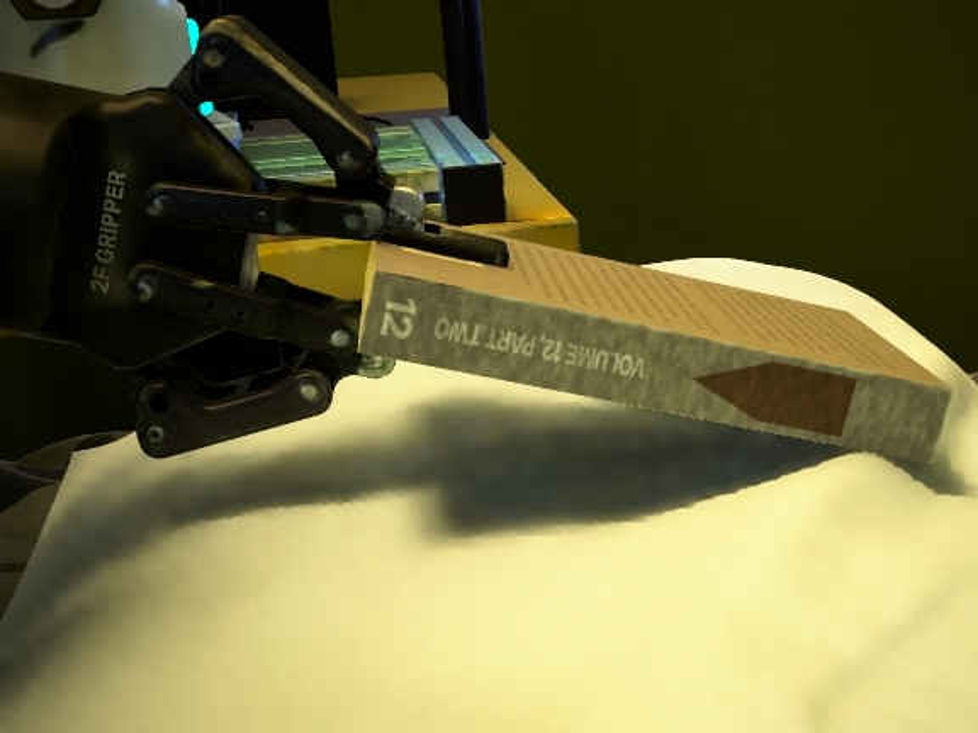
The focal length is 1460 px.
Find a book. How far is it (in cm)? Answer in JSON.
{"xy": [545, 316], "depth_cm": 40.4}
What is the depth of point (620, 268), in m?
0.50
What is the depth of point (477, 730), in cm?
32.4
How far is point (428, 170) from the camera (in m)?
0.93
